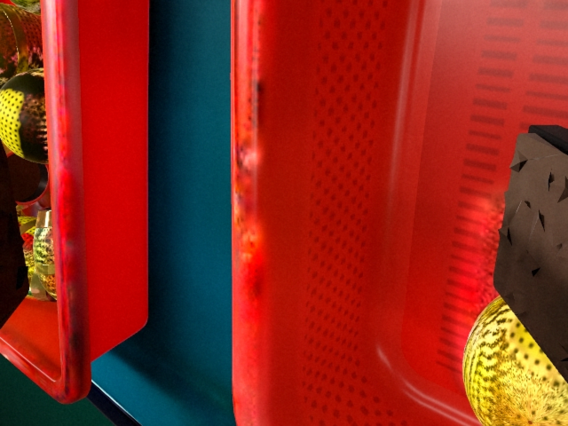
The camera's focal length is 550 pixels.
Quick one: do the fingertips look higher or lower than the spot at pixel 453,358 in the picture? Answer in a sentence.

In the picture, the fingertips appear higher than the spot at pixel 453,358.

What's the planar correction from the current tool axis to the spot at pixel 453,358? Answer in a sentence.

The alignment correction needed for the spot at pixel 453,358 in the gripper's own frame is 7.7 cm to the right and 11.2 cm down.

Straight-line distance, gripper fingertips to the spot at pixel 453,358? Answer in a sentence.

The spot at pixel 453,358 lies roughly 17.6 cm from the fingertips.

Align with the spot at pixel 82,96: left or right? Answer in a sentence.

Relative to the end effector, the spot at pixel 82,96 falls on the left.

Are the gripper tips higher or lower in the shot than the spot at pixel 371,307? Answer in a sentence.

In the shot, the gripper tips appear higher than the spot at pixel 371,307.

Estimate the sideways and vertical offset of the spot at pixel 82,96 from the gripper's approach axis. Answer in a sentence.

To center the spot at pixel 82,96 on the tool axis, the gripper moves 9.1 cm to the left and 1.9 cm down.

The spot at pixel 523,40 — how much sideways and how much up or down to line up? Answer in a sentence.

To aim the arm at the spot at pixel 523,40, jog it 8.6 cm to the right and 1.5 cm up.

